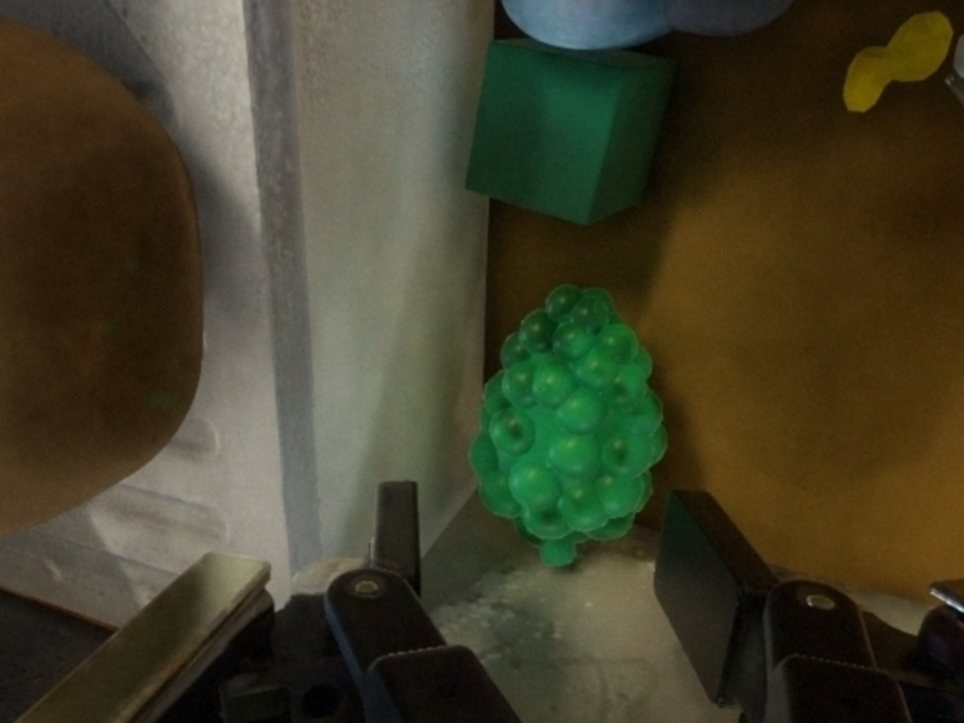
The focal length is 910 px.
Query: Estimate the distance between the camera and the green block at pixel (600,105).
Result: 171 millimeters
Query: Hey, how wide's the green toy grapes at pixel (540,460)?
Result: 49 millimeters
